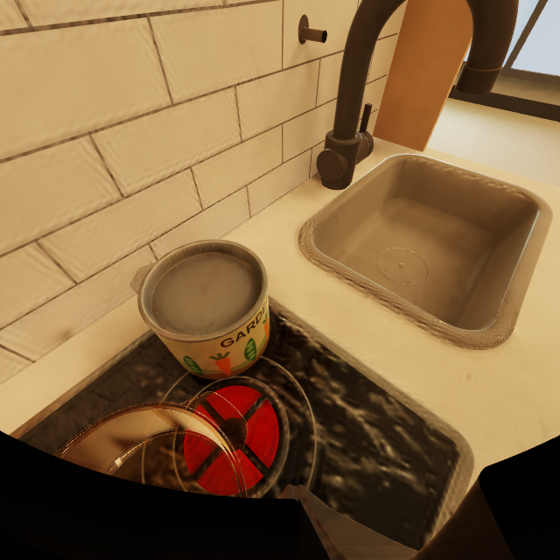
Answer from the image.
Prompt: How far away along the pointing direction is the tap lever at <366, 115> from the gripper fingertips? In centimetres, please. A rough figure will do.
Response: 23 cm.

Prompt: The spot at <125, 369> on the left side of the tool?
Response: Yes.

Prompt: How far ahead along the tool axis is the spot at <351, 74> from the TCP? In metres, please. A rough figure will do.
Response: 0.17 m.

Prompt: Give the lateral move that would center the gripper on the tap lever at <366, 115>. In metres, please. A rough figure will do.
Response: 0.09 m to the right.

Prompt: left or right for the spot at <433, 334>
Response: Right.

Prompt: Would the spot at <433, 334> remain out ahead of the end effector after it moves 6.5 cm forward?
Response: Yes.

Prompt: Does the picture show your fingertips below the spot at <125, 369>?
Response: Yes.

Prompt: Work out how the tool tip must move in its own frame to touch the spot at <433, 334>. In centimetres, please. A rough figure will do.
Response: 10 cm to the right, then 2 cm up, then 9 cm forward.

